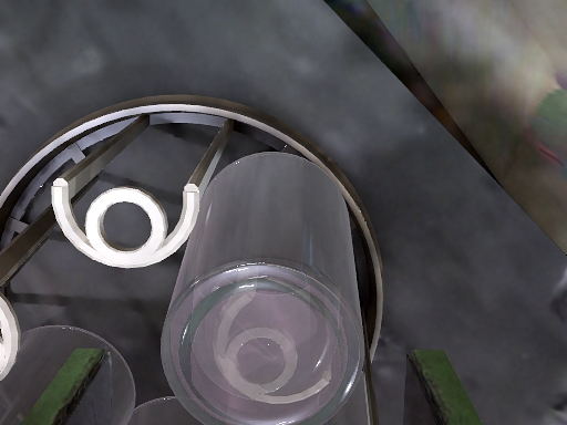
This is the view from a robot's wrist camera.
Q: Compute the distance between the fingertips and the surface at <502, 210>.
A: 8.2 in
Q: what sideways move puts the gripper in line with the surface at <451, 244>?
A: right: 3.9 in
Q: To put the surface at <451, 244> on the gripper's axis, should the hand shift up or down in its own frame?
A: down
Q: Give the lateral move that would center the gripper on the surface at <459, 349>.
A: right: 4.3 in
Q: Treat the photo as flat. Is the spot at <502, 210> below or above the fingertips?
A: above
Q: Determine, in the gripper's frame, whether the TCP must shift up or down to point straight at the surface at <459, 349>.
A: down
